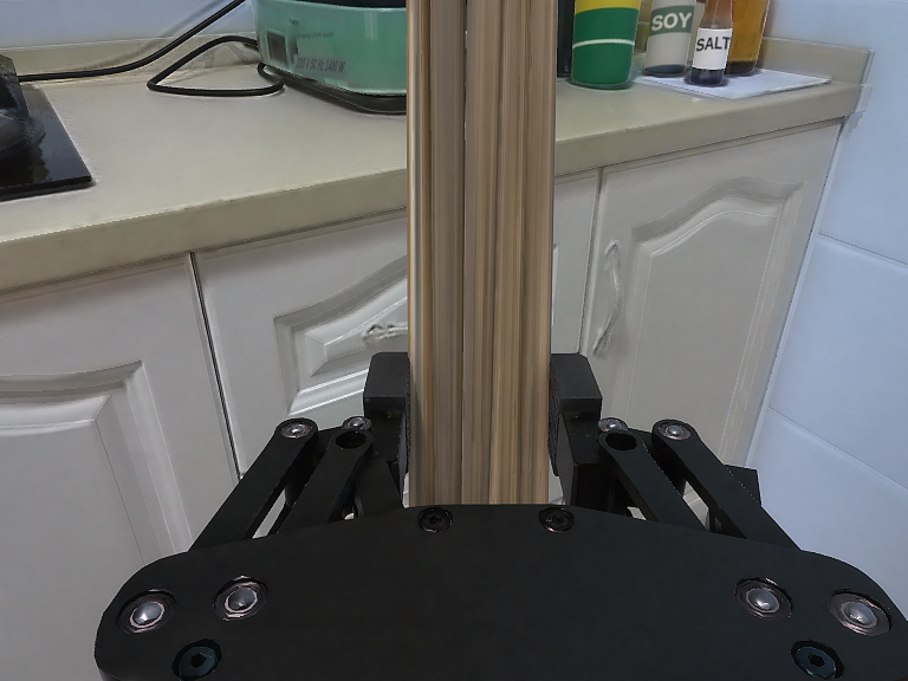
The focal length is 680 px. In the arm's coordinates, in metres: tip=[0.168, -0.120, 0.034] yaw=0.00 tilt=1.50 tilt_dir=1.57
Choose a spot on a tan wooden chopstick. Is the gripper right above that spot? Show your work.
Tan wooden chopstick: pixel (517, 31)
Going straight down, the gripper lands at: (478, 427)
Gap right in the image ≈ 0.007 m
Gap up in the image ≈ 0.020 m
Image right, in the arm's axes = (cos(yaw), sin(yaw)) = (cos(0.00), sin(0.00)) = (1.000, 0.000)
Image up, in the arm's axes = (-sin(yaw), cos(yaw)) = (0.000, 1.000)
Move = gap right * image right + gap up * image up = 0.007 * (1.000, 0.000) + 0.020 * (0.000, 1.000) = (0.007, 0.020) m
New position = tip + move = (0.168, -0.120) + (0.007, 0.020) = (0.175, -0.100) m
Length of the move = sqrt(0.007^2 + 0.020^2) = 0.021 m
Lined up (within 0.02 m)? 0.021 >= 0.02, so no
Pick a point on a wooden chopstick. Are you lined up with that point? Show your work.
Wooden chopstick: pixel (447, 76)
Going straight down, the gripper lands at: (478, 427)
Gap right in the image ≈ -0.006 m
Gap up in the image ≈ 0.018 m
Image right, in the arm's axes = (cos(yaw), sin(yaw)) = (cos(0.00), sin(0.00)) = (1.000, 0.000)
Image up, in the arm's axes = (-sin(yaw), cos(yaw)) = (0.000, 1.000)
Move = gap right * image right + gap up * image up = -0.006 * (1.000, 0.000) + 0.018 * (0.000, 1.000) = (-0.006, 0.018) m
New position = tip + move = (0.168, -0.120) + (-0.006, 0.018) = (0.162, -0.102) m
Length of the move = sqrt((-0.006)^2 + 0.018^2) = 0.019 m
Lined up (within 0.02 m)? 0.019 < 0.02, so yes
